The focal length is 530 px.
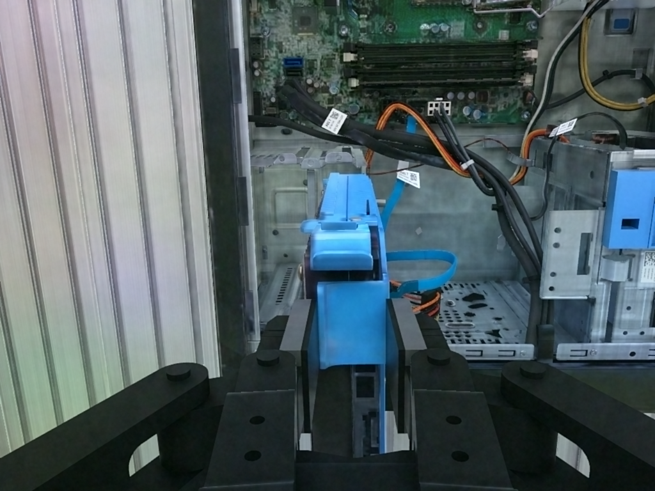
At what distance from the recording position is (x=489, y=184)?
446 millimetres

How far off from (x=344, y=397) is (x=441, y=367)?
0.064 meters

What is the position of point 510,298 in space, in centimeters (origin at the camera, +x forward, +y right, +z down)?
(46.8, 16.1, 4.7)

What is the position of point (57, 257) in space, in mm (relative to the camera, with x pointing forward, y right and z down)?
(529, -269, 12)

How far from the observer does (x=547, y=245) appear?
345 millimetres

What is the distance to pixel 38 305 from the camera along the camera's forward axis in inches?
21.81

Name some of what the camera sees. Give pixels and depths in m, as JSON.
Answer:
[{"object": "blue data cable", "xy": [431, 284], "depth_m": 0.328}]

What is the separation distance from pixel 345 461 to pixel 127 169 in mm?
473

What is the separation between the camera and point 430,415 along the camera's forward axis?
0.086m

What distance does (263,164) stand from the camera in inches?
14.04

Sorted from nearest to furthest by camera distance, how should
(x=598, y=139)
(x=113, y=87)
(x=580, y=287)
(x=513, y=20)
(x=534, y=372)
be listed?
(x=534, y=372), (x=580, y=287), (x=598, y=139), (x=513, y=20), (x=113, y=87)

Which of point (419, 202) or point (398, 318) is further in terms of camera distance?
point (419, 202)

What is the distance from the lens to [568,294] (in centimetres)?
35.4

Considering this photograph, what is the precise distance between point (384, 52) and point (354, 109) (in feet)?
0.174

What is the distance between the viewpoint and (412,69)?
45.1 centimetres

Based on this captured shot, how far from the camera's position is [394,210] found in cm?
50.3

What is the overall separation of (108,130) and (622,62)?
0.464m

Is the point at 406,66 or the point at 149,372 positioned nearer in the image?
the point at 406,66
